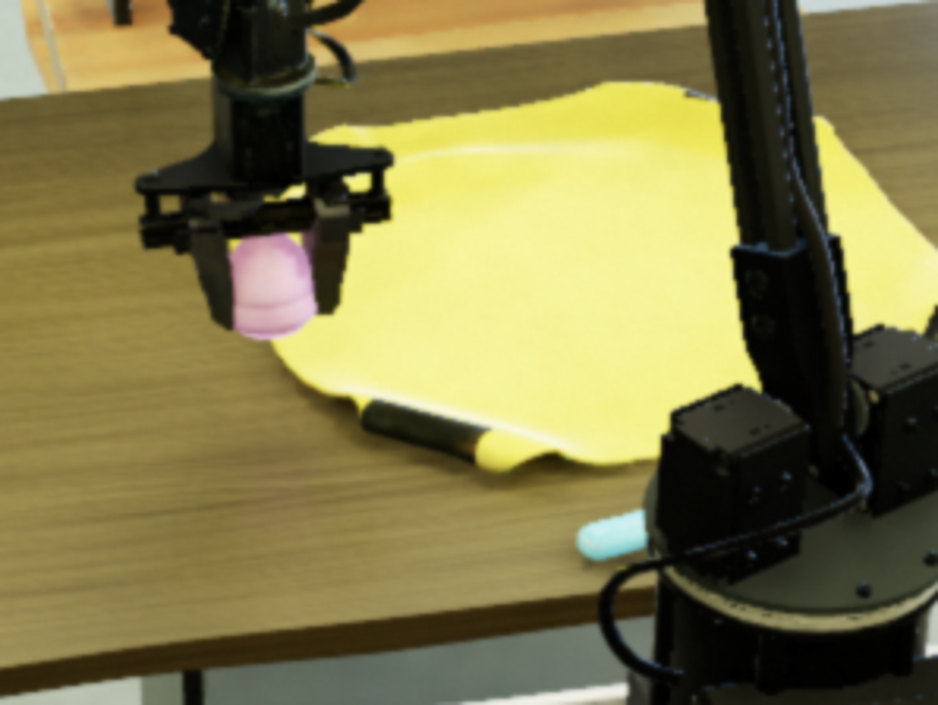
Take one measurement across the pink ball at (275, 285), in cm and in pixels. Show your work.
Actual size ≈ 3.1 cm
Edges: (233, 288), (311, 284)
Apparent size = √((311 - 233)² + (288 - 284)²) = 78 px
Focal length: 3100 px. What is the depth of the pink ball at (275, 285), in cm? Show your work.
Distance from the camera = focal length × actual size / apparent size = 3100 × 3.1 / 78 = 123.2 cm
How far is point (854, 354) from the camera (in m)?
0.96
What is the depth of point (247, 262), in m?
1.21
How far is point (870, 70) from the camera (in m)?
1.50
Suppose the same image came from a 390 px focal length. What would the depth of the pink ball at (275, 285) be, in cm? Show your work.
Distance from the camera = focal length × actual size / apparent size = 390 × 3.1 / 78 = 15.5 cm
